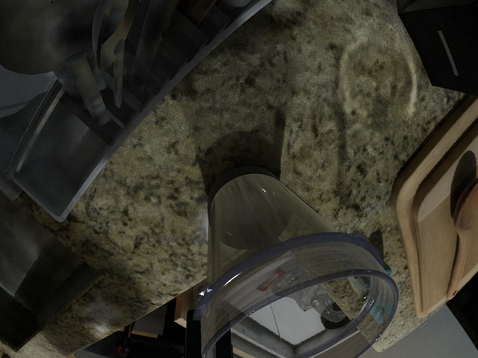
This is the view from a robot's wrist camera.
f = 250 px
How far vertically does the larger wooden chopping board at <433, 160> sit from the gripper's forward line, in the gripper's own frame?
That's 6 centimetres up, gripper frame.

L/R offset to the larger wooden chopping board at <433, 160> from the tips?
Approximately 28 centimetres right.

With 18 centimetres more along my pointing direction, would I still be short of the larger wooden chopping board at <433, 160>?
no

